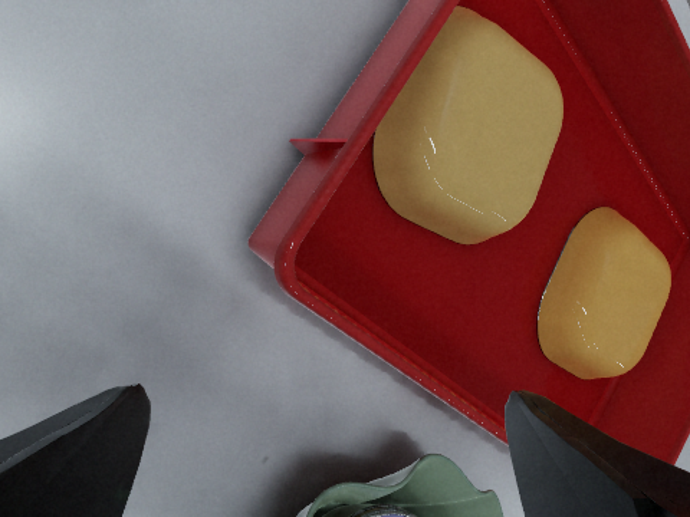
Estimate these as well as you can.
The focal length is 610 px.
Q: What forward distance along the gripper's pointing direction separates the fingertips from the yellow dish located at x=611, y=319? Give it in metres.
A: 0.252 metres
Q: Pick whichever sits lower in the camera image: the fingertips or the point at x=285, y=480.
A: the point at x=285, y=480
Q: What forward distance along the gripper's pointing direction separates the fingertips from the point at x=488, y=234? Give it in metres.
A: 0.236 metres
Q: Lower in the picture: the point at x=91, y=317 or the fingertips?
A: the fingertips
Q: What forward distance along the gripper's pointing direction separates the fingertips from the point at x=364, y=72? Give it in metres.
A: 0.248 metres
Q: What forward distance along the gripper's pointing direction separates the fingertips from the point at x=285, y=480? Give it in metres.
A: 0.112 metres
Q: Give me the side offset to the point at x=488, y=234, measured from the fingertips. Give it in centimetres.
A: right 9.6 centimetres
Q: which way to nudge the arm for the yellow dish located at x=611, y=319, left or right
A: right
